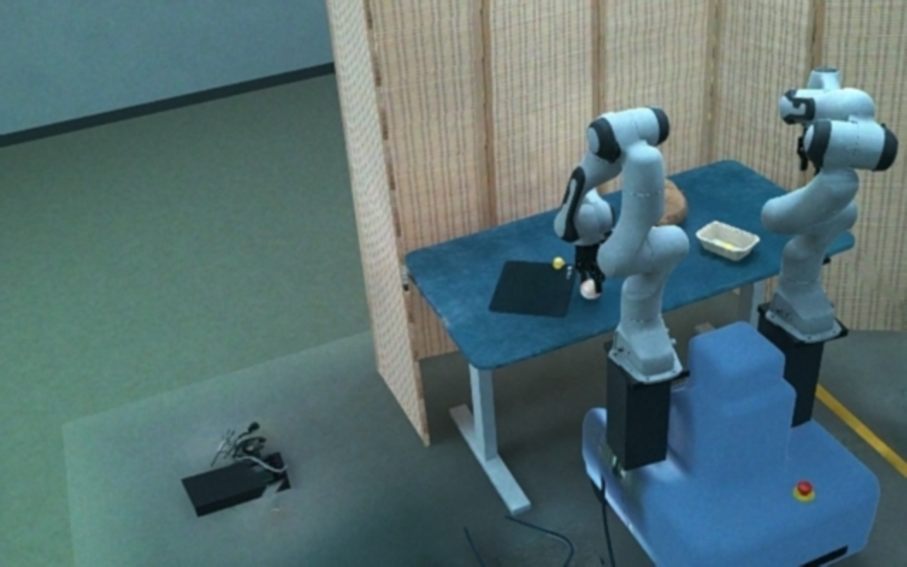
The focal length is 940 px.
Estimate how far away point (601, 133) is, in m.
2.386
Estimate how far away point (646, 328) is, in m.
2.613
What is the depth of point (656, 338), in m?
2.611
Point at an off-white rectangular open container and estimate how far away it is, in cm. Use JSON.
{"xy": [737, 237], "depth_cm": 314.7}
